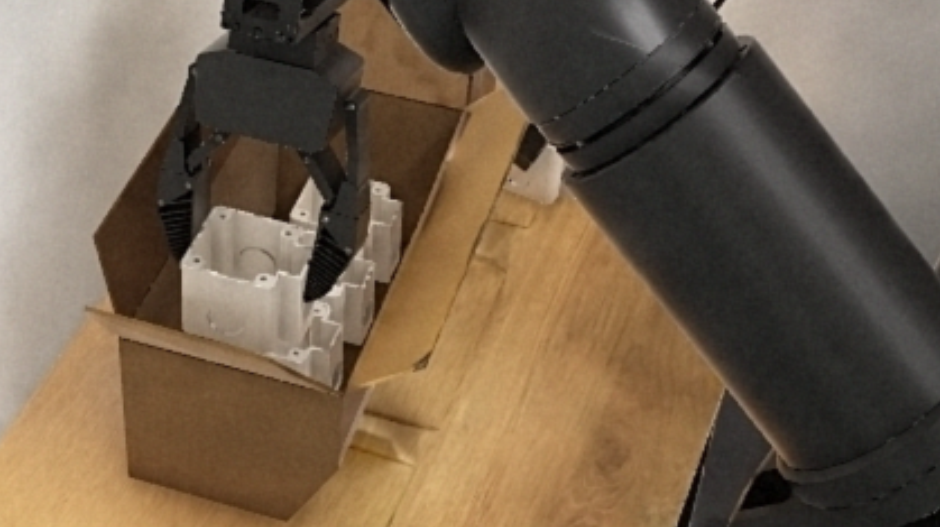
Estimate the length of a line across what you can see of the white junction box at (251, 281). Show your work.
Actual span ~ 7.0 cm
Edges: (181, 262), (302, 295)
Apparent span = sqrt((302 - 181)**2 + (295 - 262)**2) = 125 px
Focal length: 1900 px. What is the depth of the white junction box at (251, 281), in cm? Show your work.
Distance = focal length * actual span / apparent span = 1900 * 7.0 / 125 = 106.4 cm
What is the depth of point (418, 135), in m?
1.286
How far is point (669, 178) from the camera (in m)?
0.645
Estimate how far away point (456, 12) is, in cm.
68.4
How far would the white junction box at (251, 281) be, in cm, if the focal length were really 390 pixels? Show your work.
Distance = focal length * actual span / apparent span = 390 * 7.0 / 125 = 21.8 cm
